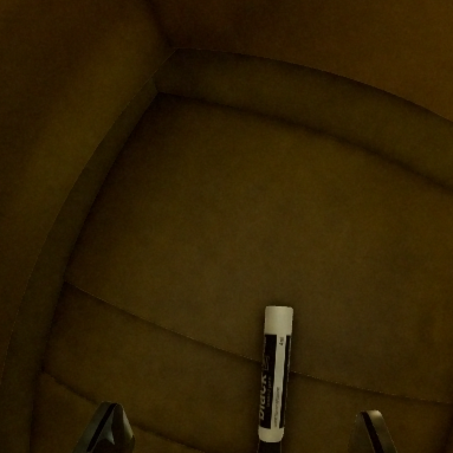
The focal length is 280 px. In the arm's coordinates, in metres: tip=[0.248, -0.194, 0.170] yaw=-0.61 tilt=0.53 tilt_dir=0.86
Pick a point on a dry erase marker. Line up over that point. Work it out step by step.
Dry erase marker: at (271, 392)
Going straight down, the gripper lands at: (243, 368)
Error right in the image ≈ 0.018 m
Error up in the image ≈ -0.013 m
Image right, in the arm's axes = (cos(yaw), sin(yaw)) = (cos(-0.61), sin(-0.61)) = (0.820, -0.573)
Image up, in the arm's axes = (-sin(yaw), cos(yaw)) = (0.573, 0.820)
Move = error right × image right + error up × image up = 0.018 × (0.820, -0.573) + (-0.013) × (0.573, 0.820) = (0.007, -0.021) m
Goal = tip + move = (0.248, -0.194) + (0.007, -0.021) = (0.255, -0.215) m
Length of the move = √(0.007² + (-0.021)²) = 0.022 m
Already lined up (within 0.02 m)? 0.022 ≥ 0.02, so no
